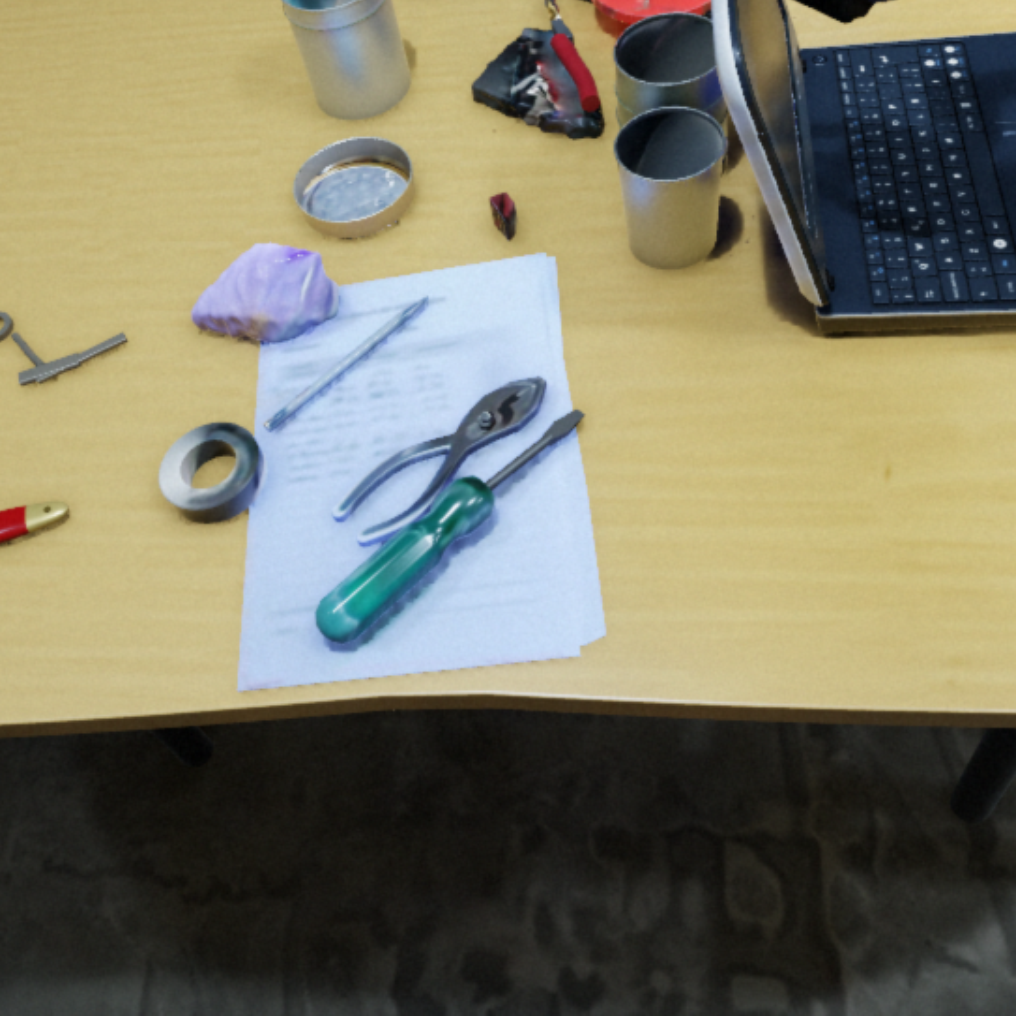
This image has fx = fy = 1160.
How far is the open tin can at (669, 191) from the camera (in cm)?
76.1
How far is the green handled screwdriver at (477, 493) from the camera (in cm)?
73.5
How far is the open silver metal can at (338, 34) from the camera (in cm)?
90.1
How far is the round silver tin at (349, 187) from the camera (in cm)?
92.8
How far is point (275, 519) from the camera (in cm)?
73.8
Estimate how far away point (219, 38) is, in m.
1.040
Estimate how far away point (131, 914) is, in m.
1.381
